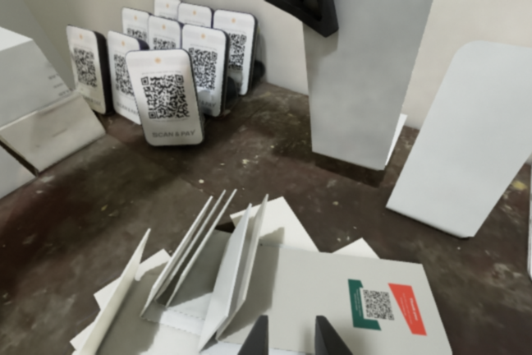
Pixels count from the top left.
how far is the qr payment stand near <159, 109> off the gripper centerline, left or right?
A. 0.205 metres to the right
B. 0.205 metres to the left
B. 0.205 metres to the left
To get my fingers lined up with point <377, 58>, which way and how far do I move sideways?
A. 0.078 metres to the right
B. 0.078 metres to the left
A. 0.078 metres to the right
Give the fingertip-relative position of point <119, 350>, gripper frame.
A. 0.150 metres to the left, 0.137 metres up and 0.106 metres forward
B. 0.150 metres to the right, 0.137 metres down and 0.106 metres forward
C. 0.150 metres to the left, 0.137 metres down and 0.106 metres forward
D. 0.150 metres to the right, 0.137 metres up and 0.106 metres forward
C. 0.150 metres to the left, 0.137 metres down and 0.106 metres forward
How big a vertical shift, in the gripper's frame, aims the gripper at the qr payment stand near <159, 109>?
A. 0.066 metres down
B. 0.066 metres up
B. 0.066 metres up
If the end effector travels 0.21 metres straight along where it's pointed, does it stop short of the qr payment stand near <159, 109>?
A. No
B. Yes
B. Yes
